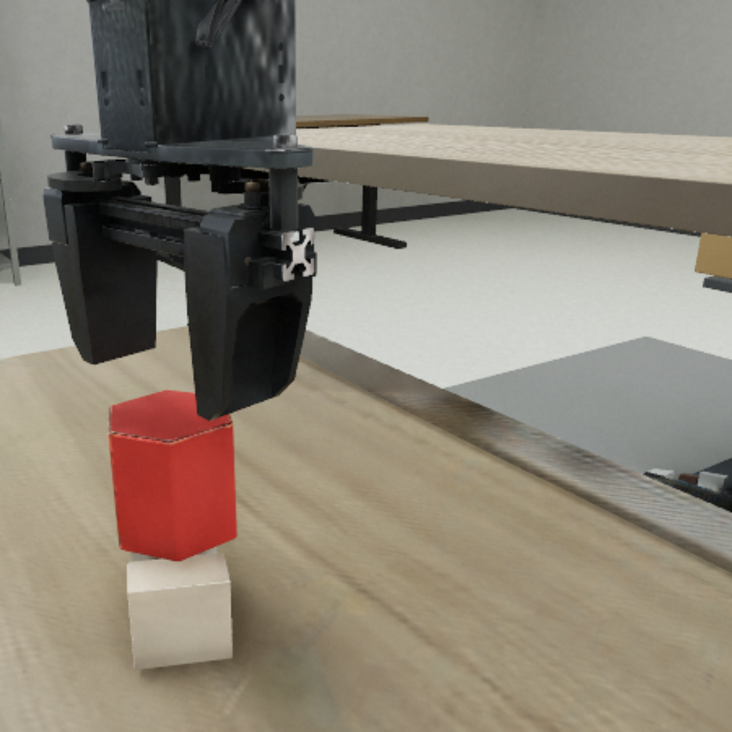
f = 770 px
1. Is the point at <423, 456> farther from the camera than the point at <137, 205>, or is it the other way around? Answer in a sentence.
Depth comparison of the point at <423, 456> and the point at <137, 205>: the farther is the point at <423, 456>.
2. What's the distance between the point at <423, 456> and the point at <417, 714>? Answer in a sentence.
In the real scene, the point at <423, 456> and the point at <417, 714> are separated by 164 millimetres, point to point.
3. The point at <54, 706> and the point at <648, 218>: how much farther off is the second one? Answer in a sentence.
Along the optical axis, the point at <648, 218> is offset behind the point at <54, 706> by 57 millimetres.
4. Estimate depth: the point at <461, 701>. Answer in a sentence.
The depth of the point at <461, 701> is 221 millimetres.
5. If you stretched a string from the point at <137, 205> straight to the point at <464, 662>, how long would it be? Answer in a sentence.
Going straight from the point at <137, 205> to the point at <464, 662> covers 165 millimetres.
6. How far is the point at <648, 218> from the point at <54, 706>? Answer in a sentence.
The distance separating the point at <648, 218> and the point at <54, 706> is roughly 235 millimetres.
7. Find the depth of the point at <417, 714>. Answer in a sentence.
The distance from the camera to the point at <417, 714> is 215 millimetres.
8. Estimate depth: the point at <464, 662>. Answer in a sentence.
The estimated depth of the point at <464, 662> from the camera is 237 millimetres.
